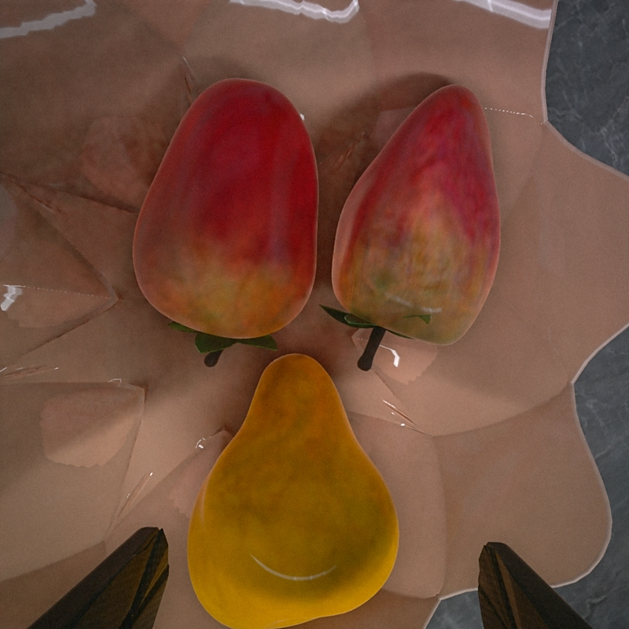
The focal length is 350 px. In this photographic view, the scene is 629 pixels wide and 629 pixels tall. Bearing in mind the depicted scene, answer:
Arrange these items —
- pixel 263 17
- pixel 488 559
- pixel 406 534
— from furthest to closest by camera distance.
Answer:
1. pixel 406 534
2. pixel 263 17
3. pixel 488 559

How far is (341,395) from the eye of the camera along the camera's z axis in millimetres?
144

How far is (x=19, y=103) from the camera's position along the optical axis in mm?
98

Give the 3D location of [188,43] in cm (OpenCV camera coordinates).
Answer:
(-3.9, -8.5, 10.8)

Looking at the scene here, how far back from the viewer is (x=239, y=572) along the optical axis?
3.40 inches

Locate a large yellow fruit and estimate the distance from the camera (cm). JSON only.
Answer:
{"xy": [273, 558], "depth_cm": 8.5}

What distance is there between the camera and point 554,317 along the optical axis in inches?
4.78

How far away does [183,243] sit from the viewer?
0.278 feet

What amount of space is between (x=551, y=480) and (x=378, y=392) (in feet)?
0.213

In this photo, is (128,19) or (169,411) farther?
(169,411)

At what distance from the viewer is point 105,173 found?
0.380 feet

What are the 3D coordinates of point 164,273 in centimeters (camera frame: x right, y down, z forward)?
(-3.8, -1.1, 8.8)

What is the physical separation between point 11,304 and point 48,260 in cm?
1.8

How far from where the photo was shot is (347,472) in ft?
0.318

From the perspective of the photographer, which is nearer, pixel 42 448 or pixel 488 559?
pixel 488 559

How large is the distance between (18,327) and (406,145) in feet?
0.437

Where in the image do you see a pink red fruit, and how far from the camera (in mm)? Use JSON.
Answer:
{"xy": [432, 170], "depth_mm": 86}

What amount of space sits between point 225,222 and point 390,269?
0.140 feet

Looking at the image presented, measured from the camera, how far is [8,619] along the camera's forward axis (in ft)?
0.319
